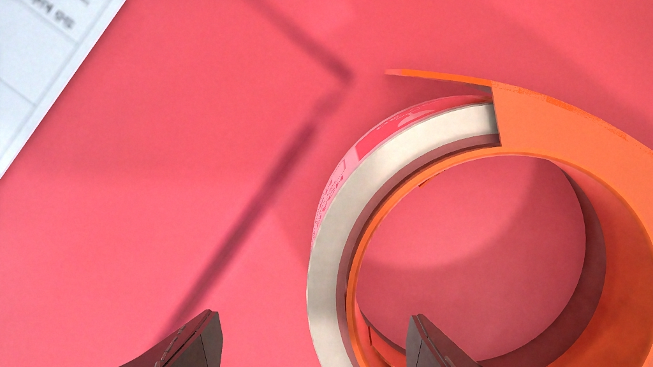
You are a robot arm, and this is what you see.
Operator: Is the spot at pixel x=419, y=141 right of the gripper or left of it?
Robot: right
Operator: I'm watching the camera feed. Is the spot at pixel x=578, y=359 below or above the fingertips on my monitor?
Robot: below
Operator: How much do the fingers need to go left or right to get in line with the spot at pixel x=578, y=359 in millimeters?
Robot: 73 mm to the right
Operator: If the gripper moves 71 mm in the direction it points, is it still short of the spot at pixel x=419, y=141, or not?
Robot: no
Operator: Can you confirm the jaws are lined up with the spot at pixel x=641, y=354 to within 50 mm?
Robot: no
